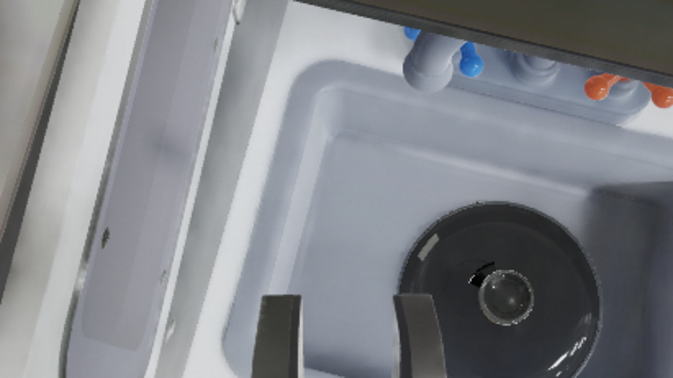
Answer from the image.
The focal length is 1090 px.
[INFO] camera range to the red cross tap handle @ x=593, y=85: 0.547 metres
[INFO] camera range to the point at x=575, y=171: 0.646 metres
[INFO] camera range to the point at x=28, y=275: 0.234 metres
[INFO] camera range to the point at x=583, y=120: 0.606 metres
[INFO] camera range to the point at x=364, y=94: 0.612 metres
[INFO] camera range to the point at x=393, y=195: 0.672 metres
